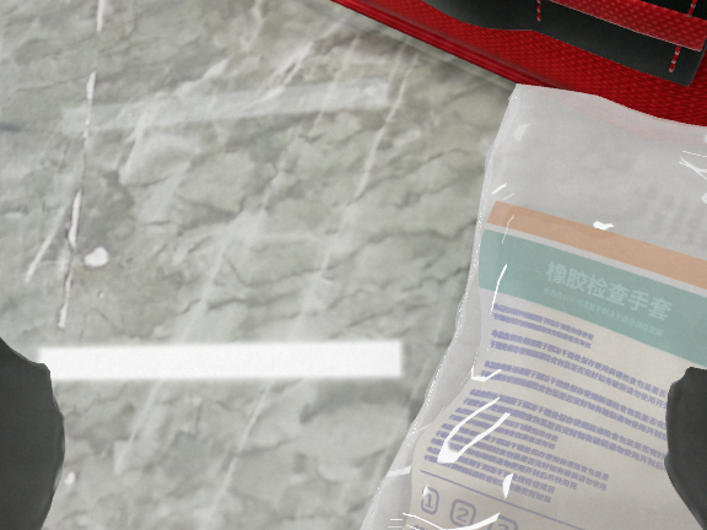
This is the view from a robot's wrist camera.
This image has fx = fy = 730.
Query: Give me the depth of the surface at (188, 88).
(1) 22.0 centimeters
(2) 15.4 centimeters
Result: (1)
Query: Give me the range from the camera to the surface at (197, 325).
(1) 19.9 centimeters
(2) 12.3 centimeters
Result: (1)
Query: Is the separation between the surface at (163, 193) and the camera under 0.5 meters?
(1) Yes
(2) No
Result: (1)
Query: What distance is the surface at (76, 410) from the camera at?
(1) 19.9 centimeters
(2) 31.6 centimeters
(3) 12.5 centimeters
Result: (1)
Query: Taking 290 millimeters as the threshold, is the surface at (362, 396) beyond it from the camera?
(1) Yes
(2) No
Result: (2)
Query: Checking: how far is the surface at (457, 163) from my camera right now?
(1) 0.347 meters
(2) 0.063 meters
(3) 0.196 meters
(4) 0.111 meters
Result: (3)
